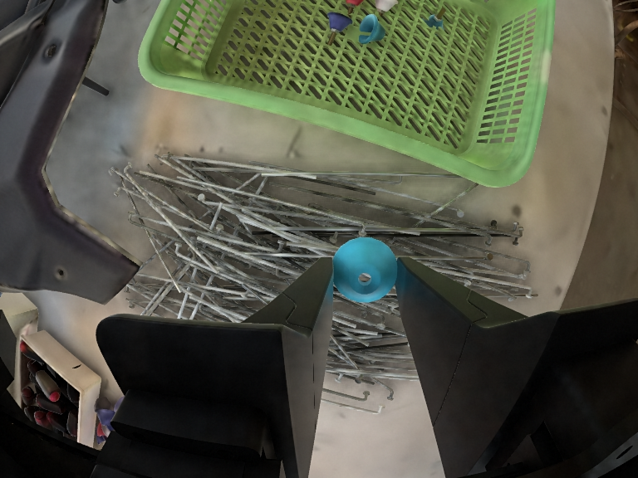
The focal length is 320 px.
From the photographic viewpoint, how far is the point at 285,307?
6.8 cm

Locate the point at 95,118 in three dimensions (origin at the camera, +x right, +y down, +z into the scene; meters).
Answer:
(-0.221, -0.120, 0.245)

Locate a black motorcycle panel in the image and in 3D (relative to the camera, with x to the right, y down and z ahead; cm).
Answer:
[76, 256], at (-17.4, 1.3, 18.4)

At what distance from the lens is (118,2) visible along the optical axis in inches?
6.66

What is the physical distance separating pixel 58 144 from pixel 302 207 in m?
0.281

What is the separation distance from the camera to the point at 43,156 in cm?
16.7

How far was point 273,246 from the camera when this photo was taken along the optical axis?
0.788 ft

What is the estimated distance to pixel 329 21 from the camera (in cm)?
21.2

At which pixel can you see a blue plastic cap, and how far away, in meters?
(382, 262), 0.101 meters

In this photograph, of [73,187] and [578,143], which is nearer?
[578,143]

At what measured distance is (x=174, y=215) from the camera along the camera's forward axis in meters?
0.248

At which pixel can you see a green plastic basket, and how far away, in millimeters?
(157,57), 176 millimeters

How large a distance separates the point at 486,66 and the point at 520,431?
267 millimetres

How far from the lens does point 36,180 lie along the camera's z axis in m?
0.165

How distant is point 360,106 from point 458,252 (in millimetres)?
138

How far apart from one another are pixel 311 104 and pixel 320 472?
33.5cm

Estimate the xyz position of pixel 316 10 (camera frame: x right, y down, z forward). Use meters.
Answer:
(-0.002, -0.188, 0.215)

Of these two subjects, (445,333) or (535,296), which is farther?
(535,296)

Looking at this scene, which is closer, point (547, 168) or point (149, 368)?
point (149, 368)

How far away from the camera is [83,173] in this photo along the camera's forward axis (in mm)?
251
